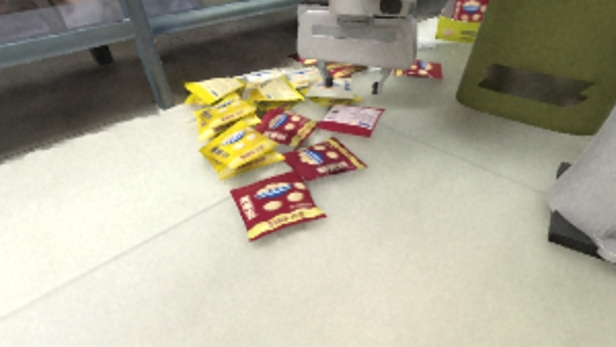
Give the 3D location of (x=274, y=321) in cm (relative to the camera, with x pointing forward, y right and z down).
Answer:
(31.0, -3.3, 15.1)

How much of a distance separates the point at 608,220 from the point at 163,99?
0.76m

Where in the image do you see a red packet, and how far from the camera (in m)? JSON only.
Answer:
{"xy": [364, 120], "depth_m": 0.605}

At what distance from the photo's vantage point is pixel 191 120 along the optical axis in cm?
67.2

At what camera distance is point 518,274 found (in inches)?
13.23

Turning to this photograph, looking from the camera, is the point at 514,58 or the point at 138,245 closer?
the point at 138,245

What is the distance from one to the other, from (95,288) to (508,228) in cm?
49.5

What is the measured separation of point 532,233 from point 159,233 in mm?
476

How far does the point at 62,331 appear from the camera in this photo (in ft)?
1.04

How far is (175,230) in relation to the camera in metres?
0.42

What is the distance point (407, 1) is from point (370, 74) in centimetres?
36.4

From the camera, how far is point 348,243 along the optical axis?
15.23 inches

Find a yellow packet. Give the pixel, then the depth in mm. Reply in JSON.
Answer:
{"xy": [212, 93], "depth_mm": 709}

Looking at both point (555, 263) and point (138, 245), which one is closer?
point (555, 263)

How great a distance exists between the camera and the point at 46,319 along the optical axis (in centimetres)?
32.9

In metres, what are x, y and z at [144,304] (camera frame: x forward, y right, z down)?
(0.335, -0.171, 0.142)

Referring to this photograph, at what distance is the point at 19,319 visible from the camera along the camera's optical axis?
331 millimetres

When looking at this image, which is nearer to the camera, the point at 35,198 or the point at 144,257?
the point at 144,257

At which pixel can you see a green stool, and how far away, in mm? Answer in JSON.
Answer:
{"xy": [590, 7], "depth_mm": 485}

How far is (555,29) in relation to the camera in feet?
1.71
